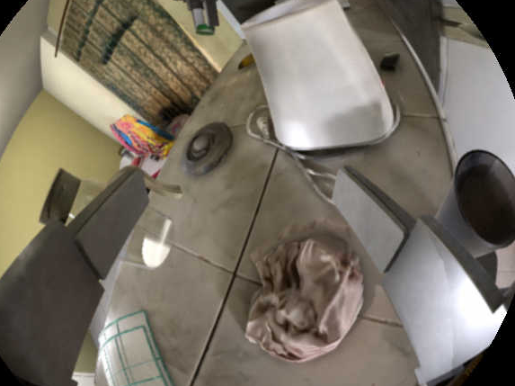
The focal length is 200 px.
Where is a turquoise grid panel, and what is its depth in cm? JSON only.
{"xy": [126, 350], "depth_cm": 23.3}
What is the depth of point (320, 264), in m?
0.168
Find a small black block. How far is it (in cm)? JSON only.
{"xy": [390, 66], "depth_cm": 22.5}
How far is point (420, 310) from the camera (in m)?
0.033
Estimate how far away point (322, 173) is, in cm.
23.2
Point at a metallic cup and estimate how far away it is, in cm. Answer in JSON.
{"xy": [464, 207], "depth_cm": 9.5}
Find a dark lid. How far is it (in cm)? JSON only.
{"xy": [195, 162], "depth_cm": 38.0}
